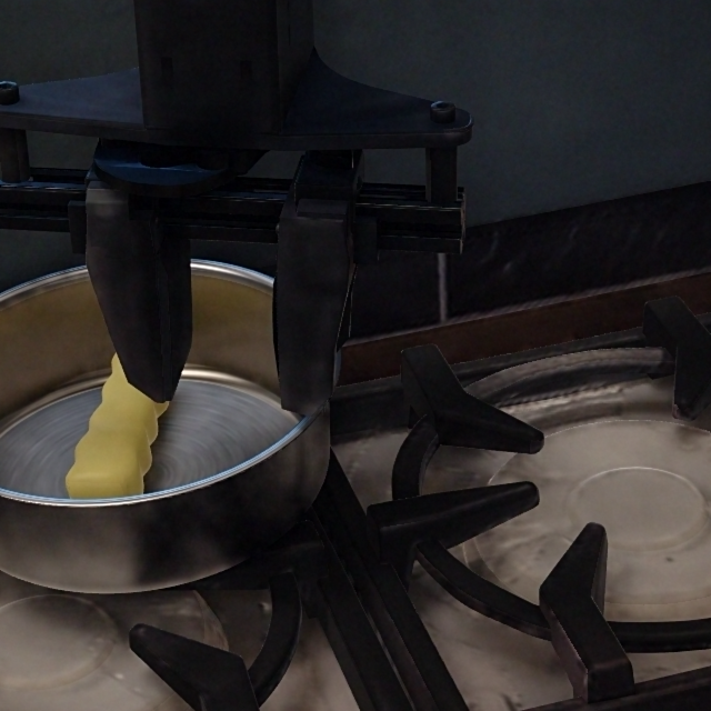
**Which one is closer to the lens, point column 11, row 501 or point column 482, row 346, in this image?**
point column 11, row 501

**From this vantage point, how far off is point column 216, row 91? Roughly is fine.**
0.47m

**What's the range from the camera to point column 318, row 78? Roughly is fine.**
0.50m

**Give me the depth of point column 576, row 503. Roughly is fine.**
0.55m

